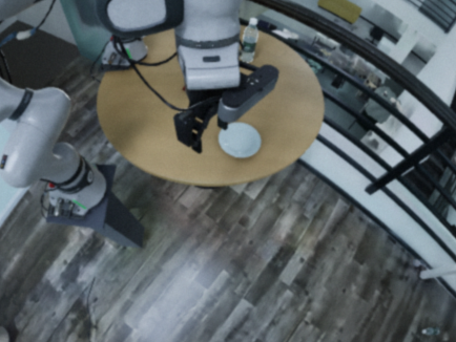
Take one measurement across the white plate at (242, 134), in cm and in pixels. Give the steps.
True size ≈ 15.3 cm
Edge pixels: (218, 140), (260, 140)
Size in the image = 260 − 218 = 42 px
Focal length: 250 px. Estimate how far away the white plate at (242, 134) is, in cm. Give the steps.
Distance from the camera = focal length × true size ÷ size in the image = 250 × 15.3 ÷ 42 = 91.1 cm
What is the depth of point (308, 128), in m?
0.948
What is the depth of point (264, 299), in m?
1.447
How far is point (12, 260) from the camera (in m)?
1.375
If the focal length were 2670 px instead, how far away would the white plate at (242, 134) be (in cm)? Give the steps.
Distance from the camera = focal length × true size ÷ size in the image = 2670 × 15.3 ÷ 42 = 972.6 cm
